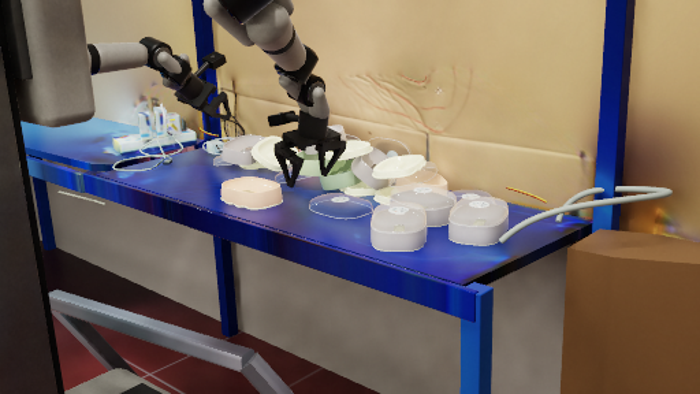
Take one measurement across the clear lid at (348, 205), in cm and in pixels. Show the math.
Real size ≈ 12.7 cm
Edge pixels: (308, 205), (371, 205)
Size in the image = 371 − 308 = 63 px
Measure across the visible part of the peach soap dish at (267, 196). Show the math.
Real size ≈ 12.8 cm
Edge pixels: (221, 192), (281, 192)
Size in the image = 281 − 221 = 60 px
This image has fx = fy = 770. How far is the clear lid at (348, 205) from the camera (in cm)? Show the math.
Depth = focal length × real size ÷ size in the image = 770 × 12.7 ÷ 63 = 155.2 cm
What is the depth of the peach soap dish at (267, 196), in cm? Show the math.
Depth = focal length × real size ÷ size in the image = 770 × 12.8 ÷ 60 = 164.3 cm
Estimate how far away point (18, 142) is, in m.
1.204
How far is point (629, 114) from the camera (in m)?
1.328
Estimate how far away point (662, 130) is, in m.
1.296
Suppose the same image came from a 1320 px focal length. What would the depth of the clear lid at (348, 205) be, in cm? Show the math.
Depth = focal length × real size ÷ size in the image = 1320 × 12.7 ÷ 63 = 266.1 cm
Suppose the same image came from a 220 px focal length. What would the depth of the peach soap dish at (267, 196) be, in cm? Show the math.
Depth = focal length × real size ÷ size in the image = 220 × 12.8 ÷ 60 = 46.9 cm
